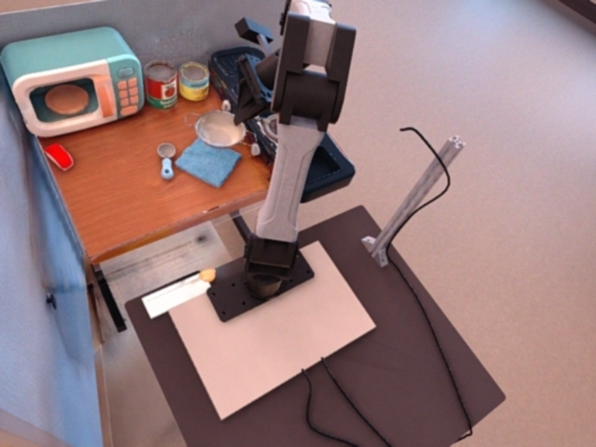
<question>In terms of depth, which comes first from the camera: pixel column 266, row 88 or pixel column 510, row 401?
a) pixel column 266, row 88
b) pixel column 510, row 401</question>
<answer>a</answer>
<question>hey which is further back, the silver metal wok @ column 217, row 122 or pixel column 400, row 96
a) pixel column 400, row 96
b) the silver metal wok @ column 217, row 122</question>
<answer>a</answer>
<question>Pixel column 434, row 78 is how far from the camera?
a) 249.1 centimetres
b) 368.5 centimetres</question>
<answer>a</answer>
